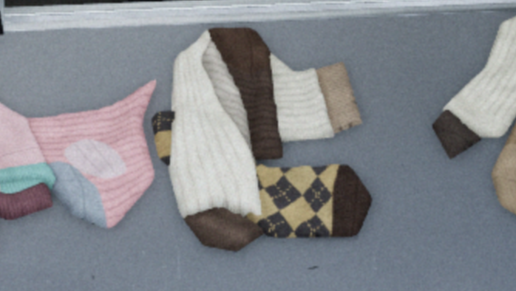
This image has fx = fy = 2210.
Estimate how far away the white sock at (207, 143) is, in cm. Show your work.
True size ≈ 7.1 cm
Edges: (171, 150), (250, 136)
Size in pixels = √((250 - 171)² + (150 - 136)²) = 80 px
Depth = focal length · true size / size in pixels = 2210 · 7.1 / 80 = 196.1 cm
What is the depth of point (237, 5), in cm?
205.4
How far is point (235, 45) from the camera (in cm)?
201.8
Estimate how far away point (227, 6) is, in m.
2.053
